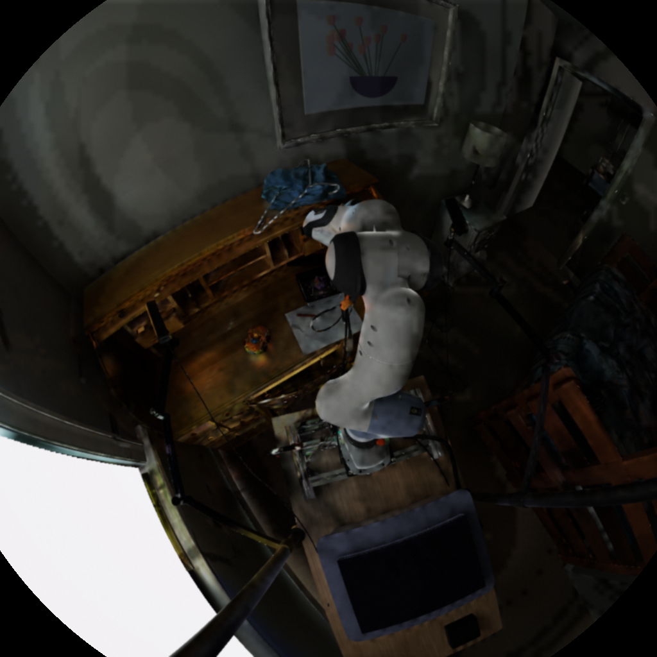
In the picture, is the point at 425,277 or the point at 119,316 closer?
the point at 425,277

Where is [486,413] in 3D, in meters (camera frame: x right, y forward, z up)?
(0.951, 1.400, -0.511)

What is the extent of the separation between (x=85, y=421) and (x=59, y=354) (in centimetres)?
24.0

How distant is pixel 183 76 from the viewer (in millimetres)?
495

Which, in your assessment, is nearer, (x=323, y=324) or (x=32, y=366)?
(x=32, y=366)

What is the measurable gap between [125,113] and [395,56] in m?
1.056

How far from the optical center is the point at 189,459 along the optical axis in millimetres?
1155

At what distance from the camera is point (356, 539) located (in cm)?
56.5

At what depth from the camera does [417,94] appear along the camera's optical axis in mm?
936

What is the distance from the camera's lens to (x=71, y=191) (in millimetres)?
530

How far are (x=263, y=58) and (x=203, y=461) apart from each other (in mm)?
1859

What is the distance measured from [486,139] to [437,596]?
203.6 cm

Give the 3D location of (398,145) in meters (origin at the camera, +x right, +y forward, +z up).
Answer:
(0.378, 1.209, 0.981)

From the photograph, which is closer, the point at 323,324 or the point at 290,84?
the point at 290,84

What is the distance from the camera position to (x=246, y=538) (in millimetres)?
1086

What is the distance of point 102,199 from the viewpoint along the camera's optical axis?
0.636 meters

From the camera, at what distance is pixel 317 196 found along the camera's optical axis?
2.786ft
